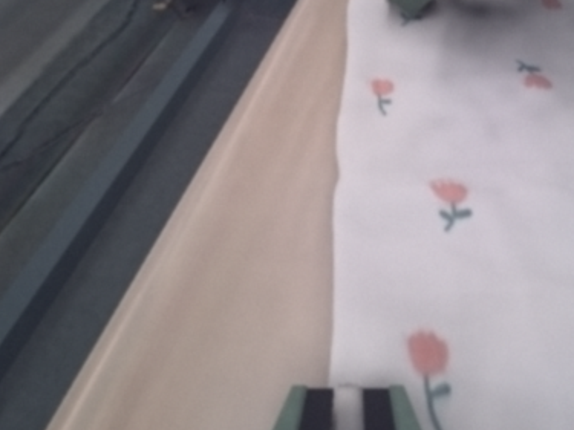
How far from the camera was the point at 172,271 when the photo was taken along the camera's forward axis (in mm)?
189

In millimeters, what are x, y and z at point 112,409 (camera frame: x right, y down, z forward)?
(-60, 68, 168)

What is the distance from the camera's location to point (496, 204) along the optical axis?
163 millimetres

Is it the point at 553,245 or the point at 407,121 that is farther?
the point at 407,121

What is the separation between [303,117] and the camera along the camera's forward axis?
22.1 centimetres

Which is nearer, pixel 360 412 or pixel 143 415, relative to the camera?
pixel 360 412

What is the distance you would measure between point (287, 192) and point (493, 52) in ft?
0.51

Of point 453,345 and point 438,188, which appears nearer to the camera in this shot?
point 453,345

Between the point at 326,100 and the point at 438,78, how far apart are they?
2.67 inches

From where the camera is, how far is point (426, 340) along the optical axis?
5.39 inches

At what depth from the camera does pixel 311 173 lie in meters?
0.20

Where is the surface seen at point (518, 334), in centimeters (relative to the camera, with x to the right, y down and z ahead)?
(8.0, 4.1, 13.4)

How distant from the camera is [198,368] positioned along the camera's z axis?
0.17 metres

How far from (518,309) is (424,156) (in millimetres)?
84

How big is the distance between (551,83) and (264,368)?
21.1cm

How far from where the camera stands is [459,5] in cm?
22.9

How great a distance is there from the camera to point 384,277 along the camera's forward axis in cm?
15.2

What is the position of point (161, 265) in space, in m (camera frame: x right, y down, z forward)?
(-0.053, 0.020, 0.192)

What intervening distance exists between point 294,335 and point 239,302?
0.090 feet

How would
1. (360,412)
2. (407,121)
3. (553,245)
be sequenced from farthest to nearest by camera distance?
(407,121) → (553,245) → (360,412)

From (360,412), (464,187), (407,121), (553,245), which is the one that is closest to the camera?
(360,412)

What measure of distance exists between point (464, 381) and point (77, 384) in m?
0.14

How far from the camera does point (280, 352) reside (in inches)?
6.54
